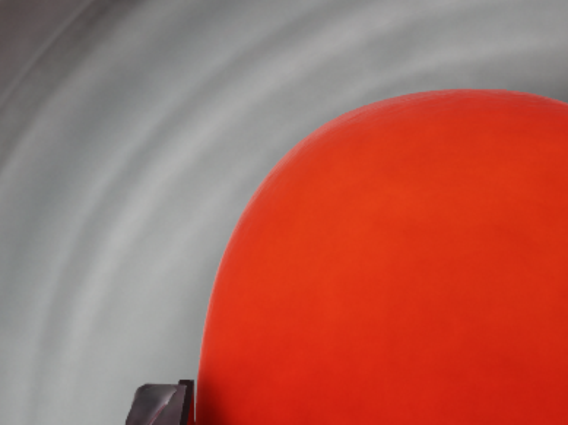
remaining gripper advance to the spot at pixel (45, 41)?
31 millimetres
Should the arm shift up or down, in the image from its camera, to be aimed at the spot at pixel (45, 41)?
up
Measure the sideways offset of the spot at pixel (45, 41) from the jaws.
left: 68 millimetres
